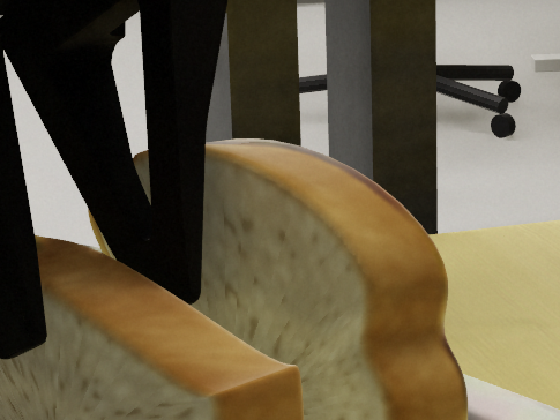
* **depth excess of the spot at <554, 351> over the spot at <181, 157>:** 48 cm
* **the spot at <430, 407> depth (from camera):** 32 cm
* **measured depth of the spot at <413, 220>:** 33 cm
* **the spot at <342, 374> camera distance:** 32 cm
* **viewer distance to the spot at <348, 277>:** 31 cm
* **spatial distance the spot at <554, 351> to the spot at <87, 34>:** 50 cm
